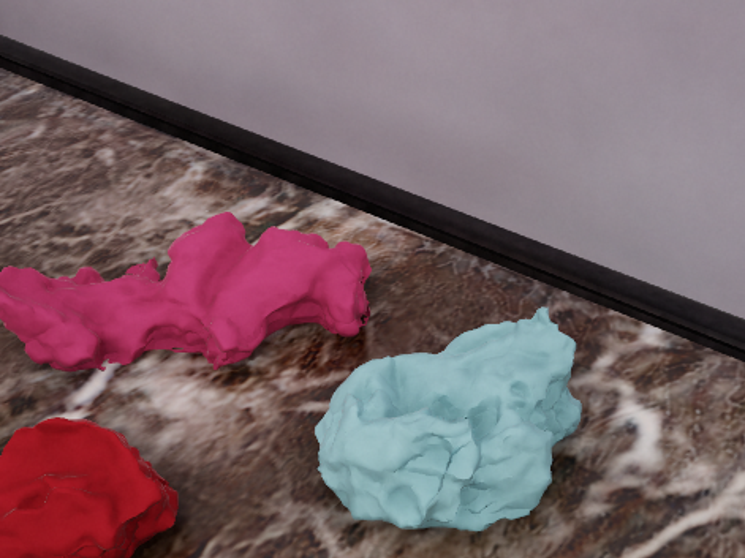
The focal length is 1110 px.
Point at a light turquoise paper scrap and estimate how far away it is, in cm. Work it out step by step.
Location: (473, 402)
Opposite edges: (322, 478), (575, 398)
Apparent size = √((575 - 322)² + (478 - 398)²) = 265 px
Actual size ≈ 6.3 cm
Depth = focal length × actual size / apparent size = 1110 × 6.3 / 265 = 26.4 cm
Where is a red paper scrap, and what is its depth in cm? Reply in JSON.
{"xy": [81, 476], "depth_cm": 22.9}
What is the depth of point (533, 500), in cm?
25.2
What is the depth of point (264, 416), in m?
0.280
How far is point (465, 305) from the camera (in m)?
0.316
